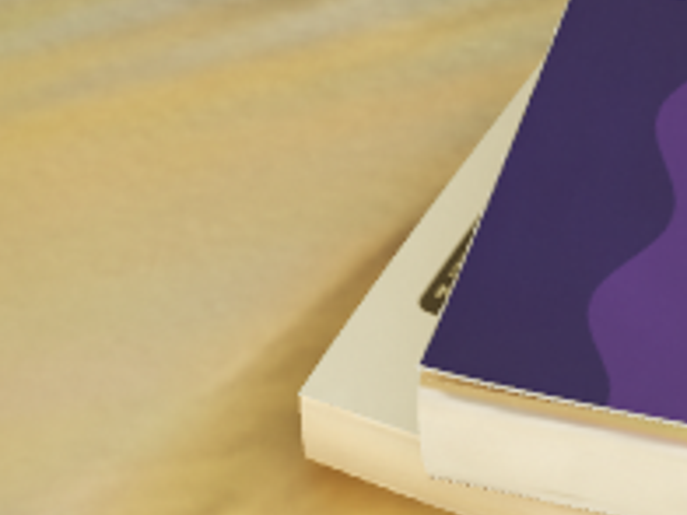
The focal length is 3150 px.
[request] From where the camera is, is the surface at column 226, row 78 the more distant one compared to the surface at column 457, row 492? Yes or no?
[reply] yes
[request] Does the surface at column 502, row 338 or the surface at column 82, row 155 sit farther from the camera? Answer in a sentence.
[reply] My answer is the surface at column 82, row 155.
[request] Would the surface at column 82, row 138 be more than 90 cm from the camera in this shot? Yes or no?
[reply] no
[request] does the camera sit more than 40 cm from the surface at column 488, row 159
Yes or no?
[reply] yes
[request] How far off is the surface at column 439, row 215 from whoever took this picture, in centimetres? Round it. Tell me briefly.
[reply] 57 cm or so.
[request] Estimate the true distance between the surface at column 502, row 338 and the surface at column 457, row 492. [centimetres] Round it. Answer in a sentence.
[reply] That's roughly 4 cm.
